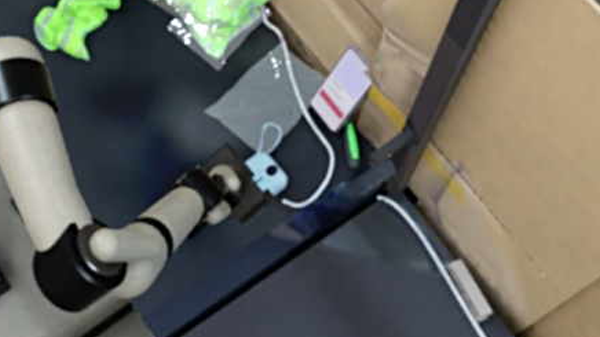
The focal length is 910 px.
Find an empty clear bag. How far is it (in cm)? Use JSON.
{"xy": [259, 96], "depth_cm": 160.2}
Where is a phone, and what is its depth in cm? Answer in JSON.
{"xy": [340, 87], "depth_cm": 153.9}
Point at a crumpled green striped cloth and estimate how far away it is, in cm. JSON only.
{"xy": [83, 15], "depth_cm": 165.3}
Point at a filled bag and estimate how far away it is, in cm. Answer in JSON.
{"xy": [209, 6], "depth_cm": 158.8}
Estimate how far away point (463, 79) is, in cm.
121.8
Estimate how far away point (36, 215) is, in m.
0.99
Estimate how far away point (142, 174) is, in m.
1.53
